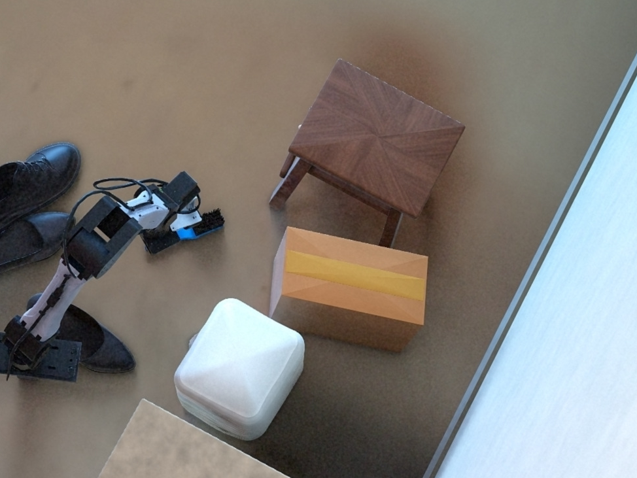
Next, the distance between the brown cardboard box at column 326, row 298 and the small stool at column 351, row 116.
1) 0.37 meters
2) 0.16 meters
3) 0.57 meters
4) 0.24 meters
1
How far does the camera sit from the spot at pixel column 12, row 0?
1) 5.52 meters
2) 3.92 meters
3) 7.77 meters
2
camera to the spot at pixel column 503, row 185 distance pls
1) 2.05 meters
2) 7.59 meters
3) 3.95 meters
3
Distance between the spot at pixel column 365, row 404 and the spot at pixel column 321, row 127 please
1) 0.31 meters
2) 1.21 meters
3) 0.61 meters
3
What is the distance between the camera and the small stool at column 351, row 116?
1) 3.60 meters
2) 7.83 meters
1
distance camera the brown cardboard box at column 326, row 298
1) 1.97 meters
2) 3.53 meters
2
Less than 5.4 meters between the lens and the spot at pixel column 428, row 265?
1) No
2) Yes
2
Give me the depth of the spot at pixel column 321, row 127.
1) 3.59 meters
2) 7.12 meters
1
